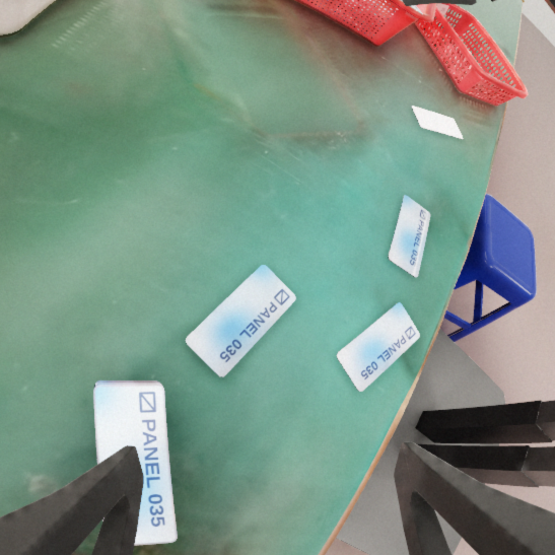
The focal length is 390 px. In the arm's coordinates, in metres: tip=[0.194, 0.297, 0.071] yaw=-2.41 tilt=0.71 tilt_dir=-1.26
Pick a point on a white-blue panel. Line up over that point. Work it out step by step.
White-blue panel: pixel (370, 361)
Where the gripper would land: (190, 434)
Offset right in the picture: about 0.139 m
Offset up in the picture: about 0.051 m
Picture right, in the arm's axes = (cos(yaw), sin(yaw)) = (cos(-2.41), sin(-2.41)) = (-0.744, -0.668)
Picture up, in the arm's axes = (-sin(yaw), cos(yaw)) = (0.668, -0.744)
Move = offset right * picture right + offset up * picture up = 0.139 * (-0.744, -0.668) + 0.051 * (0.668, -0.744) = (-0.069, -0.131) m
Goal = tip + move = (0.194, 0.297) + (-0.069, -0.131) = (0.125, 0.166) m
Distance to move = sqrt((-0.069)^2 + (-0.131)^2) = 0.148 m
Lined up to begin with (within 0.02 m)? 0.148 >= 0.02, so no
